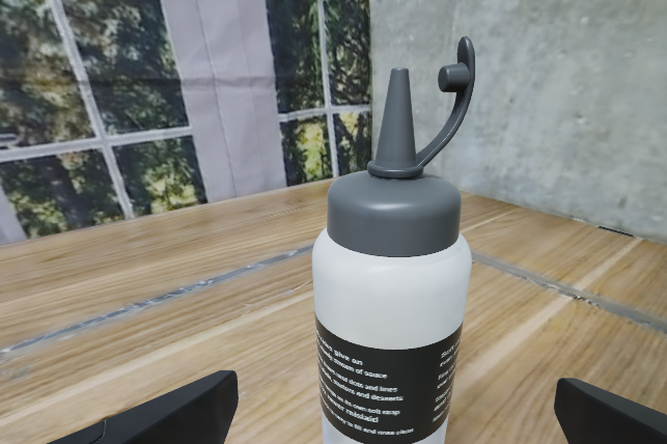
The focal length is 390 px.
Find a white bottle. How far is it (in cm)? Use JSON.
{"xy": [379, 298], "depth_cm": 12.4}
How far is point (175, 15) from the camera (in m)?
0.522
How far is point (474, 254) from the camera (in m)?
0.470
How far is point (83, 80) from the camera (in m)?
0.479
